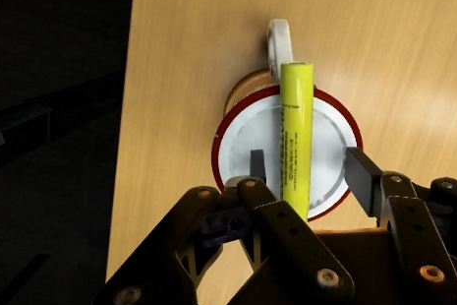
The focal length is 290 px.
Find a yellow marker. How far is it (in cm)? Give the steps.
Location: (300, 175)
Opposite edges: (280, 141), (311, 141)
Span in the image = 311 − 280 = 31 px
Physical span ≈ 1.7 cm
Distance from the camera = focal length × physical span / span in the image = 290 × 1.7 / 31 = 15.9 cm
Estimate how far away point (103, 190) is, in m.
1.081
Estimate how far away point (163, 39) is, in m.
0.243
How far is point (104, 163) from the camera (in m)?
1.053
